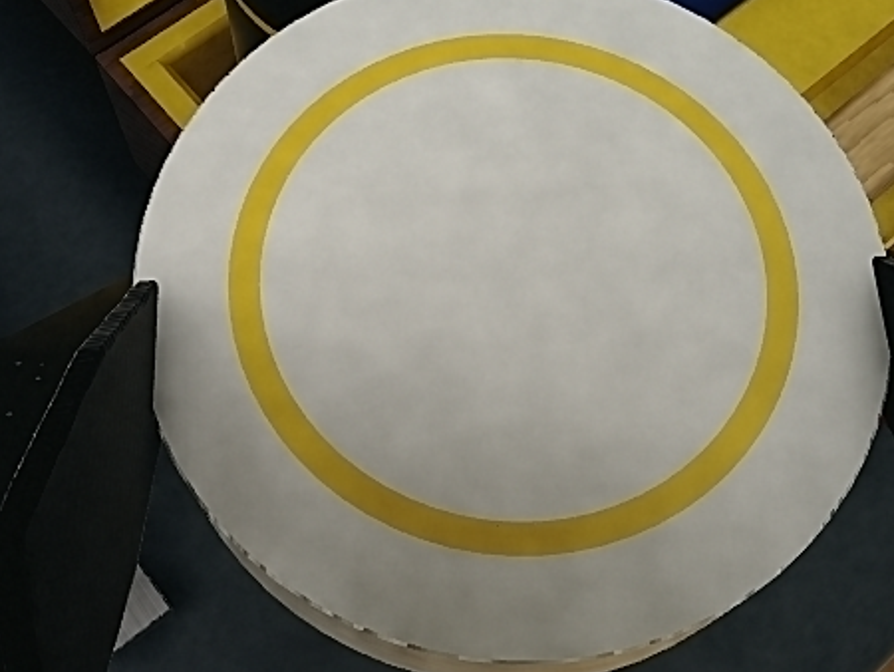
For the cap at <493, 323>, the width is 7 centimeters.
